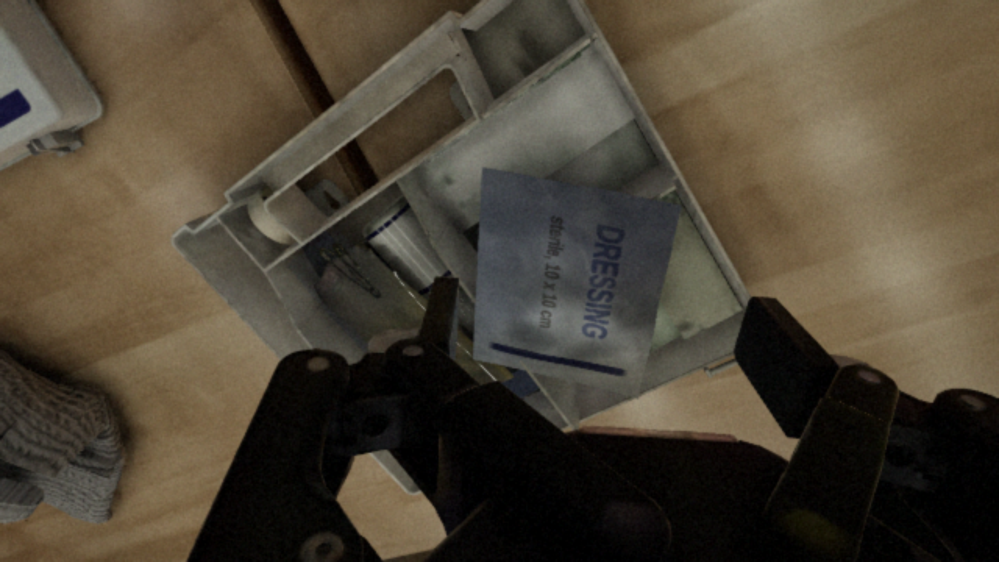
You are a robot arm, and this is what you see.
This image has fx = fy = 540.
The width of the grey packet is 8 centimetres.
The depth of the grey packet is 25 centimetres.
